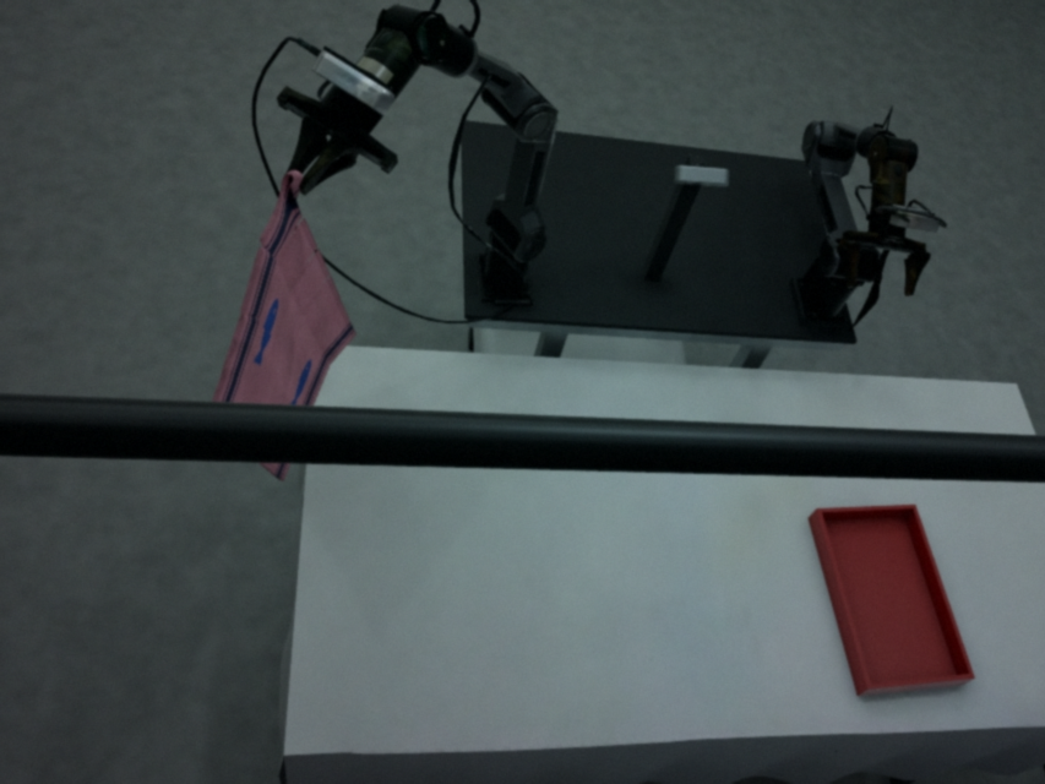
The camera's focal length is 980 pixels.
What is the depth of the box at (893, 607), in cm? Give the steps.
Physical size ≈ 31.9 cm
Opposite edges: (865, 506), (916, 689)
Size in the image = √((916 - 865)² + (689 - 506)²) = 190 px
Distance from the camera = focal length × physical size / size in the image = 980 × 31.9 / 190 = 164.5 cm
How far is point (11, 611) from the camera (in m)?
2.003
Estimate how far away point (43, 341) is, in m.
2.340
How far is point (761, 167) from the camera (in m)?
2.073
